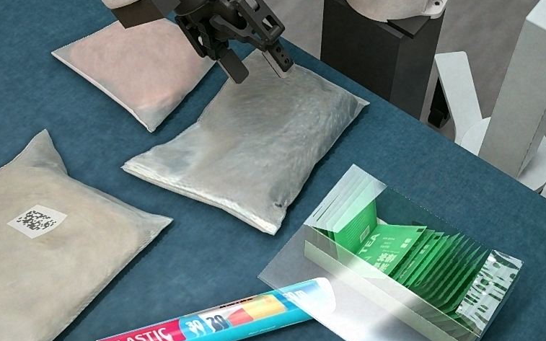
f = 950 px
The distance from the camera to the grey bag at (291, 125) comes out to 1.25m.
In camera coordinates, pixel (58, 20) has a depth of 1.42m.
From the viewpoint of this photo, the green sachet at (384, 257) is 1.17m away.
Pixel (418, 124) appears at a camera distance of 1.32m.
From the grey bag at (291, 125) to the green sachet at (384, 257) it is 0.22m.
Measured point to point, pixel (418, 124) and pixel (259, 19) are 0.42m apart.
Seen from the camera, pixel (259, 19) lies at a depth of 0.97m.
The distance between the lens and pixel (500, 246) is 1.22m.
